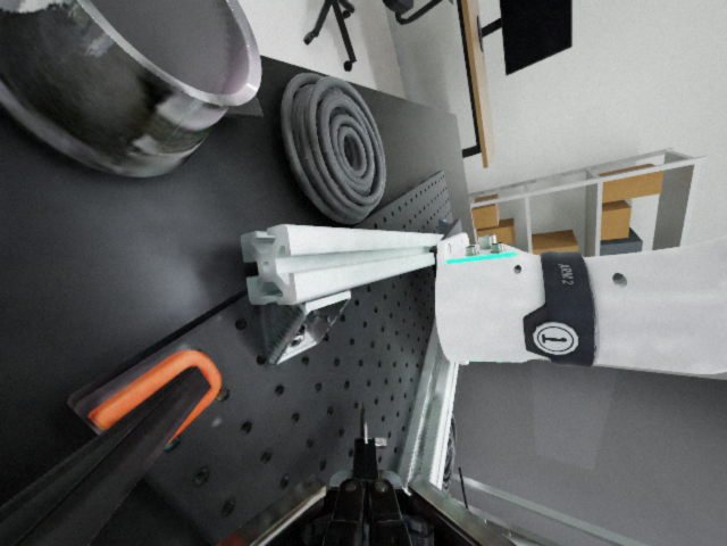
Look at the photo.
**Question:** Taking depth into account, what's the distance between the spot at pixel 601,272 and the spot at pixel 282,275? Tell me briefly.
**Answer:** 28.0cm or so.

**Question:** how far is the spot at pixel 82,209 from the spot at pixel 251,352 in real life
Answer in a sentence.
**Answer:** The distance is about 9.6cm.

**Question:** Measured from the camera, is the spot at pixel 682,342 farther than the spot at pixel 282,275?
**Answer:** Yes.

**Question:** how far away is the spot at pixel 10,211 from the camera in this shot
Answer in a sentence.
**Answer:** I'd say 8.5cm.

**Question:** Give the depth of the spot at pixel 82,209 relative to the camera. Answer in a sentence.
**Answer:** I'd estimate 9.9cm.

